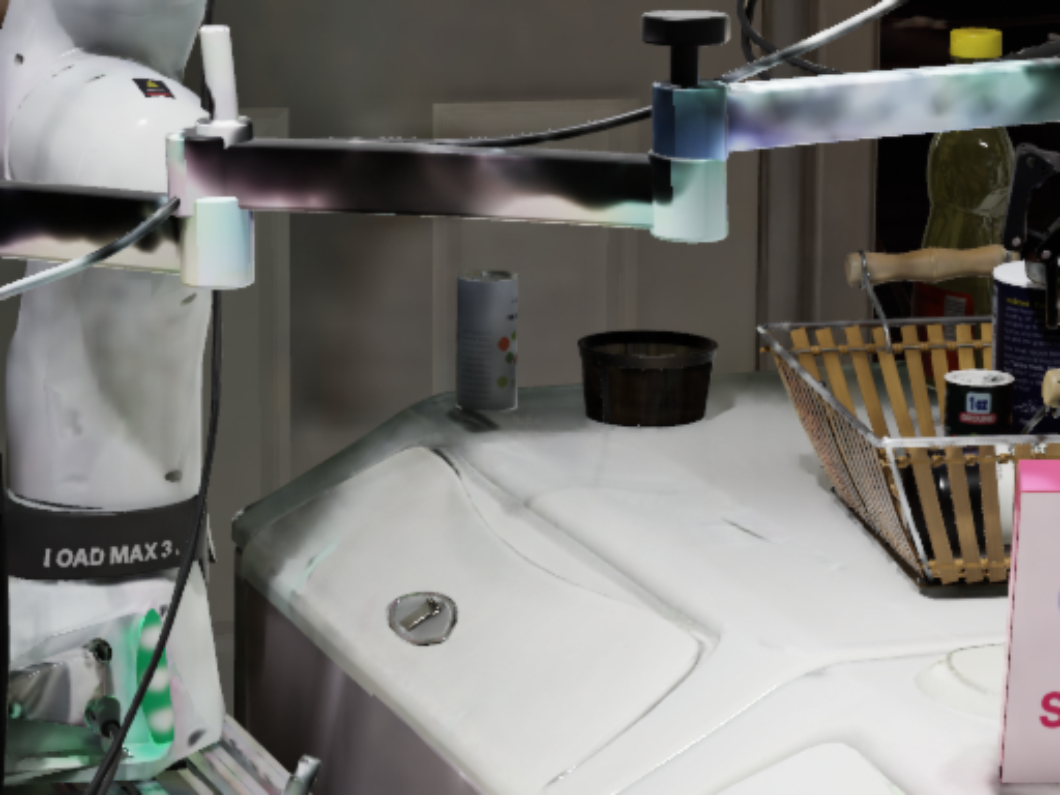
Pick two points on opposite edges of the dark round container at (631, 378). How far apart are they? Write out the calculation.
Real span ≈ 8.3 cm
Edge pixels: (582, 378), (710, 378)
Span in pixels = 710 − 582 = 128 px
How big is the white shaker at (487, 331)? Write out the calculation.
Real span ≈ 9.3 cm
Edge pixels: (486, 409), (488, 269)
Span in pixels = √((488 − 486)² + (409 − 269)²) = 140 px
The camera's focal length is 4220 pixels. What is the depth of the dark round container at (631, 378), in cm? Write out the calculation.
Distance = focal length × real span / span in pixels = 4220 × 8.3 / 128 = 273.6 cm
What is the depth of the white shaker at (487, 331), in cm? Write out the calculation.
Distance = focal length × real span / span in pixels = 4220 × 9.3 / 140 = 280.3 cm
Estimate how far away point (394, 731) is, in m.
2.442
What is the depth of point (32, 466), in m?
2.333
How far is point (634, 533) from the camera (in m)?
2.456
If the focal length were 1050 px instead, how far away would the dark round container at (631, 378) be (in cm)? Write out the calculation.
Distance = focal length × real span / span in pixels = 1050 × 8.3 / 128 = 68.1 cm
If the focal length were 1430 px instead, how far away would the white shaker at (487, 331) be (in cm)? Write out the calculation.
Distance = focal length × real span / span in pixels = 1430 × 9.3 / 140 = 95.0 cm
